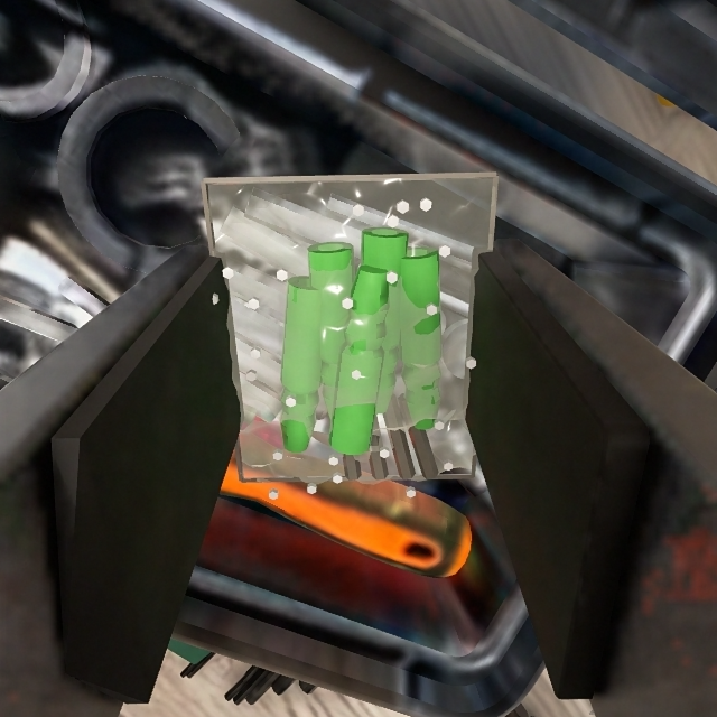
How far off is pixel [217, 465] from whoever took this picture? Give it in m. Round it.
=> It's 0.08 m away.
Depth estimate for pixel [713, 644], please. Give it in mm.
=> Roughly 33 mm.
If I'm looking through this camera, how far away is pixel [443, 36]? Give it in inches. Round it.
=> 4 in or so.
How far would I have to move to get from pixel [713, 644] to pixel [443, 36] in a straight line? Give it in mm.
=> Straight line: 86 mm.
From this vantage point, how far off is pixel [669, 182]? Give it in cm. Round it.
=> Its depth is about 10 cm.
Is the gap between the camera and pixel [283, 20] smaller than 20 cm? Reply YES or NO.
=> YES
